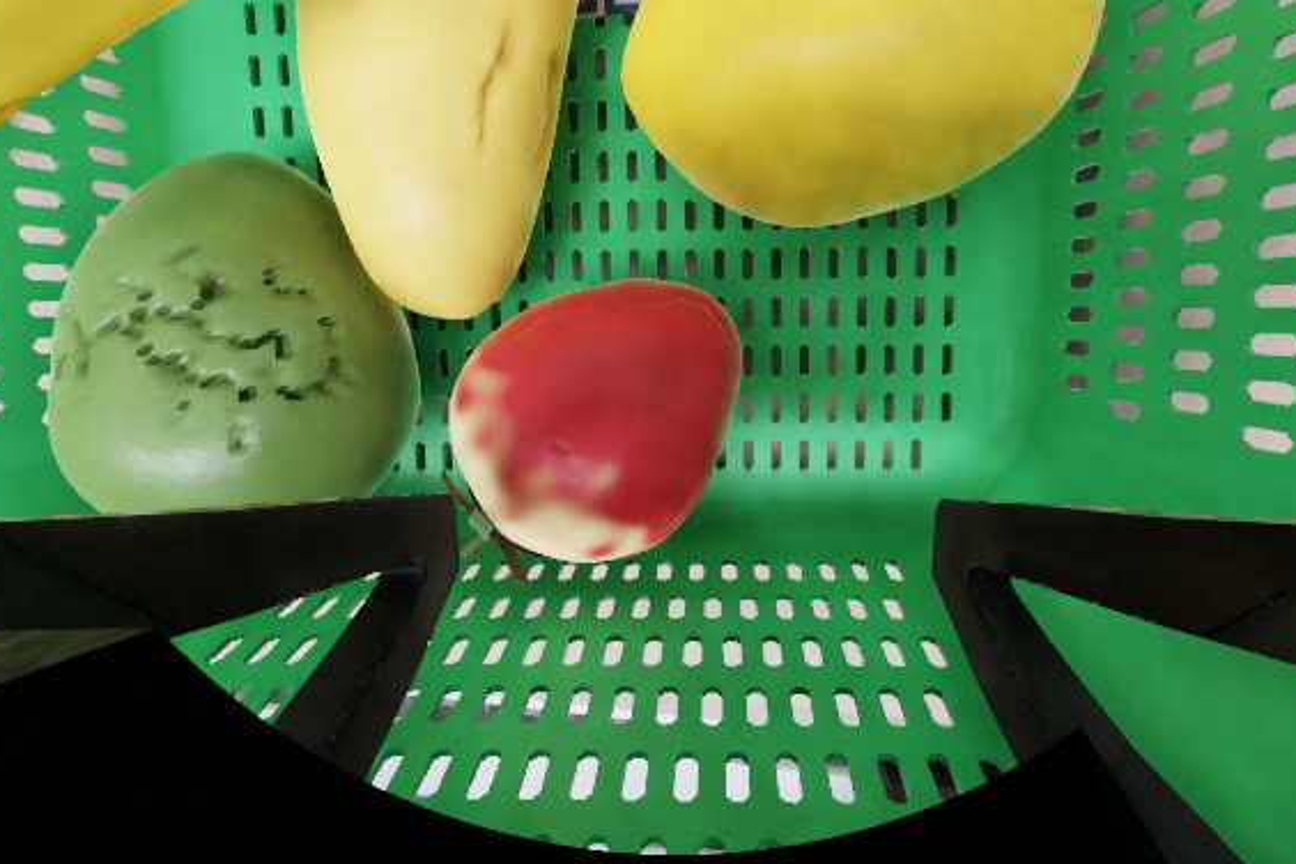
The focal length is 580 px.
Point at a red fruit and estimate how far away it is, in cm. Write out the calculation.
Location: (607, 465)
Opposite edges: (457, 461), (737, 391)
Size in pixels = sqrt((737 - 457)^2 + (461 - 391)^2) = 289 px
Real size ≈ 5.3 cm
Depth = focal length * real size / size in pixels = 580 * 5.3 / 289 = 10.6 cm
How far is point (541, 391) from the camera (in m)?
0.097
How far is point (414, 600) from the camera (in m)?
0.078
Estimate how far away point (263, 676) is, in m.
0.103
